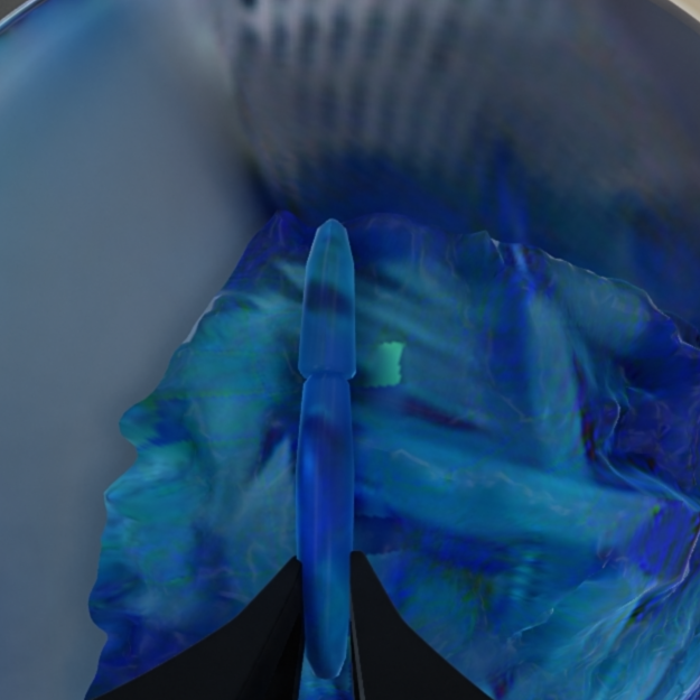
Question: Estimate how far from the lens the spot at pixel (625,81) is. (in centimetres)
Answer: Somewhere near 4.7 centimetres.

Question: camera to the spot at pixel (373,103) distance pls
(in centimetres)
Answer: It's about 7.7 centimetres away.

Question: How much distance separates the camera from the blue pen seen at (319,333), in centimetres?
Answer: Depth: 8.6 centimetres.

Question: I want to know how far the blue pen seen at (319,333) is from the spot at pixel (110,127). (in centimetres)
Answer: Somewhere around 7.4 centimetres.

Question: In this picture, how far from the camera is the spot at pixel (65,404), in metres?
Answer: It's 0.062 metres away.

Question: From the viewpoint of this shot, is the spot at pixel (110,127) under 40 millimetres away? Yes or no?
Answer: no

